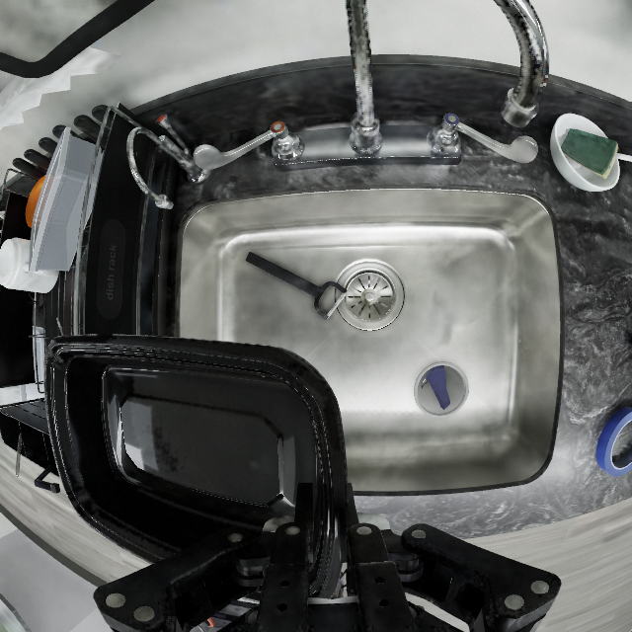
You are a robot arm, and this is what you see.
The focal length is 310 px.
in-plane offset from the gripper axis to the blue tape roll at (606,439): Right: 40.5 centimetres, then down: 8.1 centimetres.
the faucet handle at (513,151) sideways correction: Right: 20.9 centimetres.
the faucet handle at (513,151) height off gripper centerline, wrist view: Up: 27.0 centimetres.
